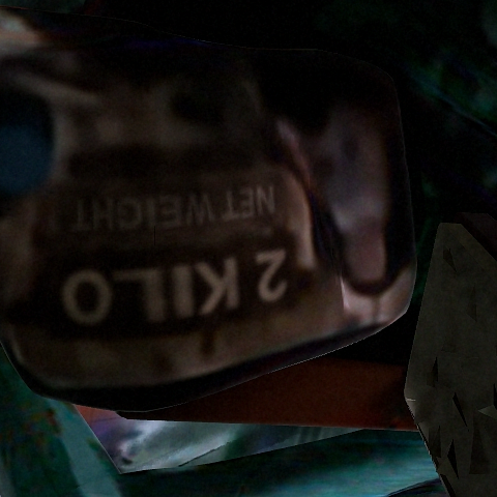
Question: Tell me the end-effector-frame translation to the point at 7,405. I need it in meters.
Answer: Left by 0.138 m, down by 0.235 m, forward by 0.288 m.

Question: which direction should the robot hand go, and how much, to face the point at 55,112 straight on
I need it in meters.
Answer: Left by 0.030 m, up by 0.006 m.

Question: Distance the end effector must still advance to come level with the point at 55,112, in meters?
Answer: About 0.070 m.

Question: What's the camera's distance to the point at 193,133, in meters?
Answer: About 0.133 m.

